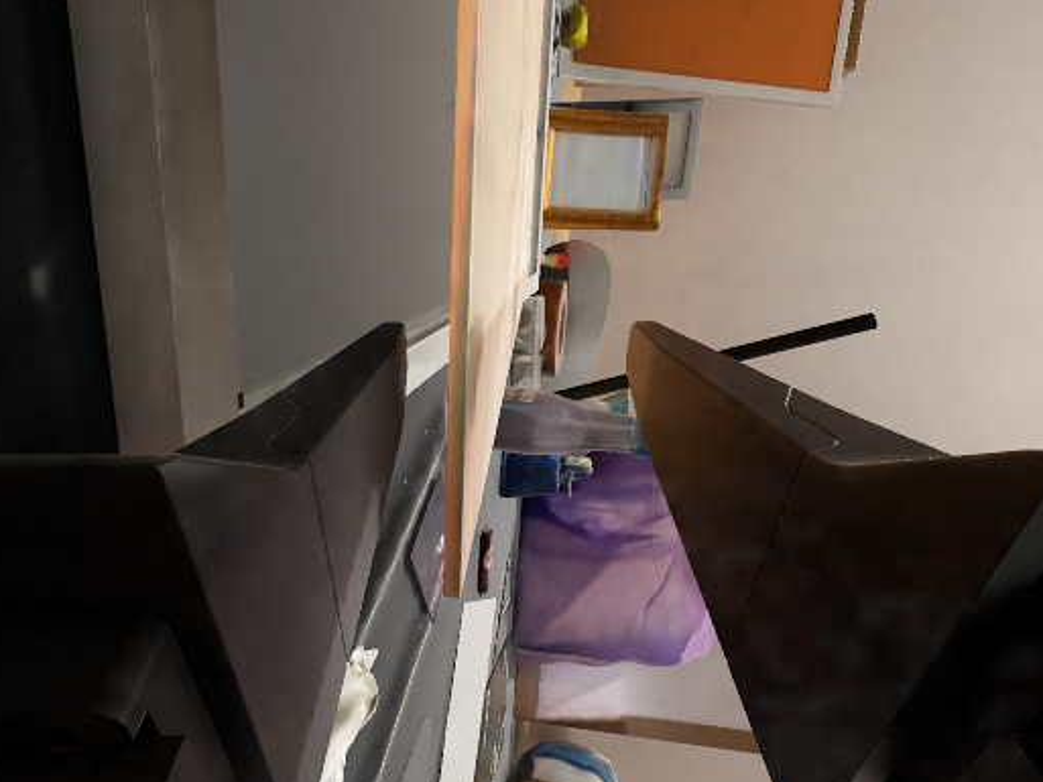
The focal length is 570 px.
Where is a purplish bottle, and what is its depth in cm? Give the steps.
Pixel: (517, 431)
Edge pixels: (561, 452), (569, 400)
Apparent size = √((569 - 561)² + (452 - 400)²) = 53 px
Physical size ≈ 4.2 cm
Distance = focal length · physical size / apparent size = 570 · 4.2 / 53 = 45.2 cm
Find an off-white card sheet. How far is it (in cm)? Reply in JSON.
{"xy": [458, 744], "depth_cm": 57.4}
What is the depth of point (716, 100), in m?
1.285
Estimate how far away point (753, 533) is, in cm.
7.1
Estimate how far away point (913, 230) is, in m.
1.211
